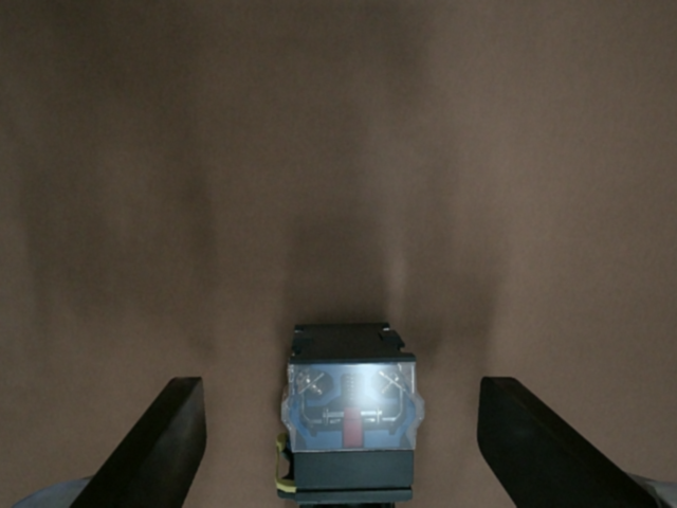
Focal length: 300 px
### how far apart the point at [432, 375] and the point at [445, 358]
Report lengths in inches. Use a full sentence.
The distance separating the point at [432, 375] and the point at [445, 358] is roughly 0.3in.

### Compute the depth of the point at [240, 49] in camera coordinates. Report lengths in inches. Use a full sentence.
The camera depth at the point at [240, 49] is 3.5in.

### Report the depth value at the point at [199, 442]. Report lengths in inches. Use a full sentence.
The point at [199, 442] appears at a camera distance of 2.8in.

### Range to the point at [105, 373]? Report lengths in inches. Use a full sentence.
From the lens, the point at [105, 373] is about 3.9in away.

